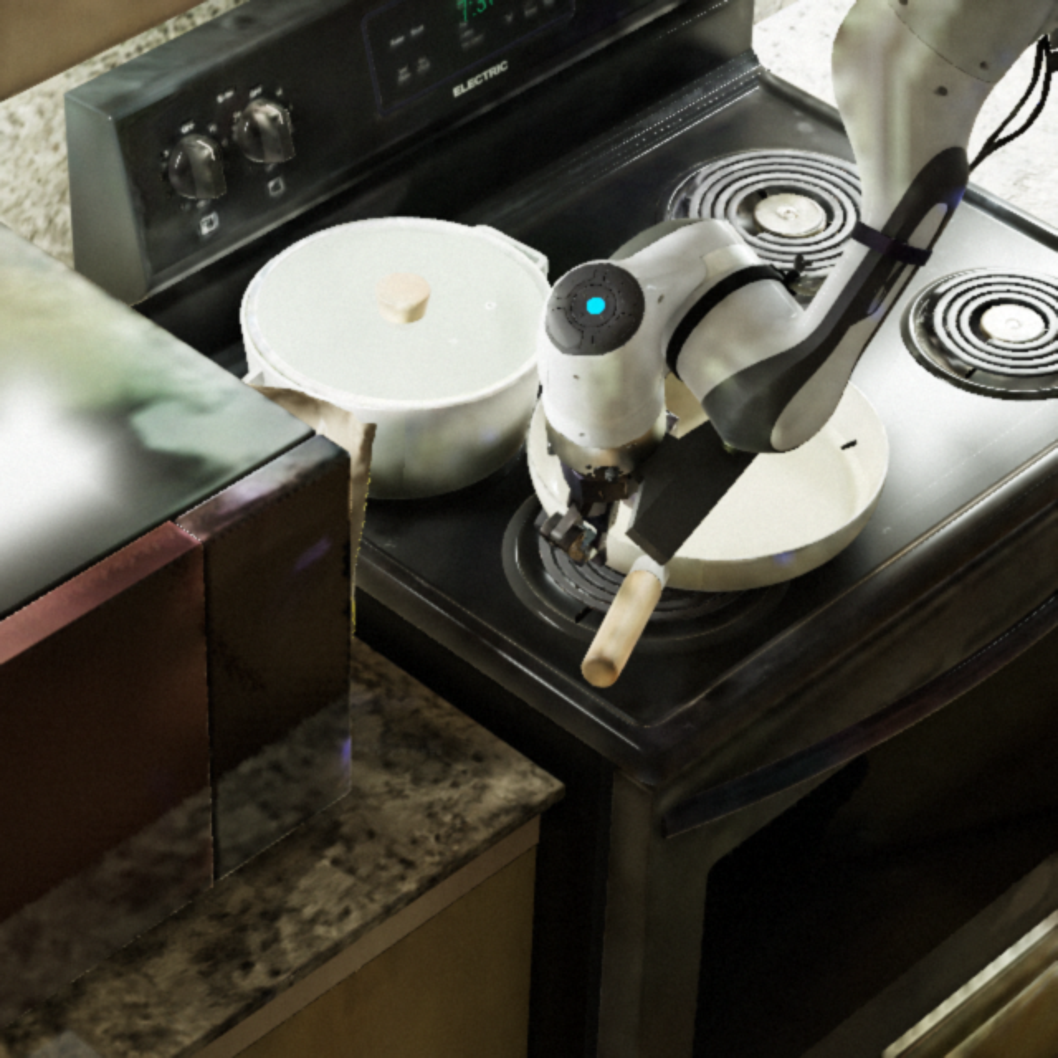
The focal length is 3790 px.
Operator: Where along the depth axis is the pot lid, counting from the camera?
Robot: 9.8 ft from the camera.
Operator: Estimate the camera's range to the range knob near (270, 128).
Robot: Approximately 9.9 ft.
Operator: What is the distance between the pot lid near (395, 338) and the range knob near (270, 128), measured point to point?
Robot: Around 0.6 ft, point to point.
